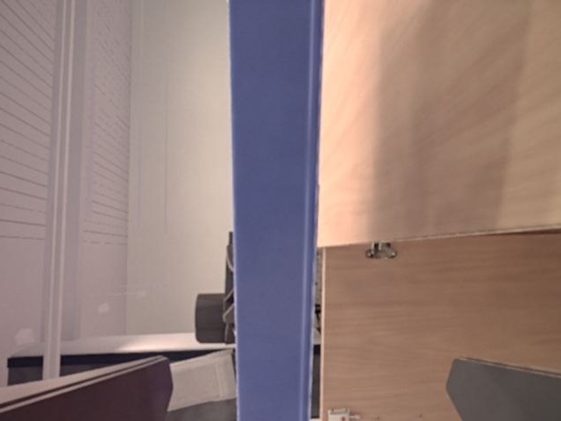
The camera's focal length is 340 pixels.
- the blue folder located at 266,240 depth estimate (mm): 149
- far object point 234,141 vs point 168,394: point 234,141
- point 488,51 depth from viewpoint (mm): 179
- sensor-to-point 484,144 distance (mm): 184
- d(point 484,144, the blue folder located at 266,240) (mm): 127
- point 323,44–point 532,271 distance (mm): 806
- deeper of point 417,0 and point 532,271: point 532,271
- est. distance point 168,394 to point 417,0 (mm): 285
